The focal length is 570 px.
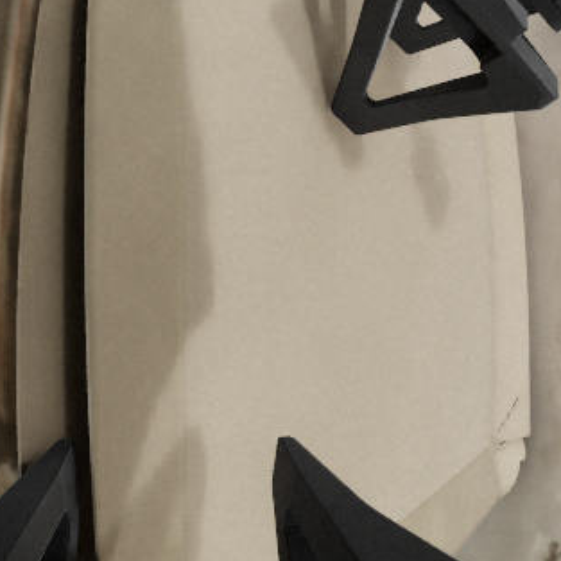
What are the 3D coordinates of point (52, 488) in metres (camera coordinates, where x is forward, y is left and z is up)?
(0.083, 0.036, -0.034)

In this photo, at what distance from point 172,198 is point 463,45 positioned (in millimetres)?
360

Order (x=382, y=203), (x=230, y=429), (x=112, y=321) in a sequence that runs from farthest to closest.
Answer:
(x=382, y=203), (x=230, y=429), (x=112, y=321)

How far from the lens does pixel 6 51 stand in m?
0.111

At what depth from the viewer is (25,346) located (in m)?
0.095

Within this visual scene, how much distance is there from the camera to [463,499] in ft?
1.078

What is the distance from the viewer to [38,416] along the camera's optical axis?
0.097 meters

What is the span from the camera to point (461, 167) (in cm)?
35.7

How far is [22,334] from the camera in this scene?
0.094m

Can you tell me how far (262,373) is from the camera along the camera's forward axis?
6.43 inches

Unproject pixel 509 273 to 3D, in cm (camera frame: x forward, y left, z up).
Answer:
(42.3, -17.9, 0.6)

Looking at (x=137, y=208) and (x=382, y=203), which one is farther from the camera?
(x=382, y=203)

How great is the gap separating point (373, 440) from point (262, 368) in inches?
3.38

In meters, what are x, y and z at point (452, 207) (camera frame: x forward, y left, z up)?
(0.331, -0.103, 0.043)

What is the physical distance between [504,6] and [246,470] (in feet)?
0.480

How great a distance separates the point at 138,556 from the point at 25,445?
3.7 centimetres

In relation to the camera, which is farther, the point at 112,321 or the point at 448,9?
the point at 448,9

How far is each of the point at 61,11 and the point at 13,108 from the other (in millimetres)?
25

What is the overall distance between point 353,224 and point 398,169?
0.060 m

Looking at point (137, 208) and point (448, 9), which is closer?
point (137, 208)

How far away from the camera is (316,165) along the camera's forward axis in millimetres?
196

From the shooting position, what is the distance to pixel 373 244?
9.11 inches

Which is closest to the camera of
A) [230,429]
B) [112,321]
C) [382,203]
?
[112,321]
